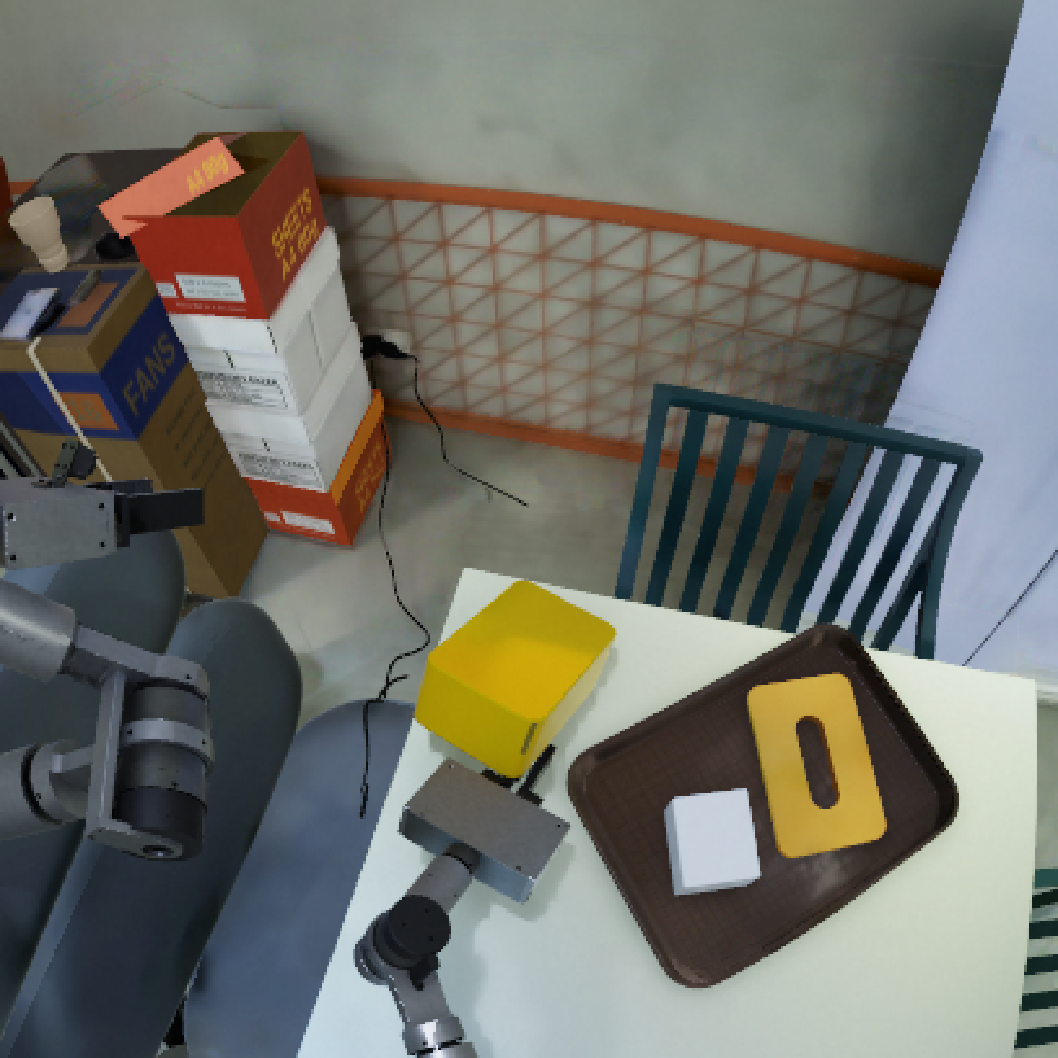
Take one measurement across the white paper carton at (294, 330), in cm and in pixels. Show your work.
Real size ≈ 35.3 cm
Opposite edges: (199, 383), (347, 301)
Size in the image = √((347 − 199)² + (383 − 301)²) = 169 px
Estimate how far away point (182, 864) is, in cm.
93.7
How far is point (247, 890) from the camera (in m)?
1.11
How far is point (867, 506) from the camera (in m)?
1.13
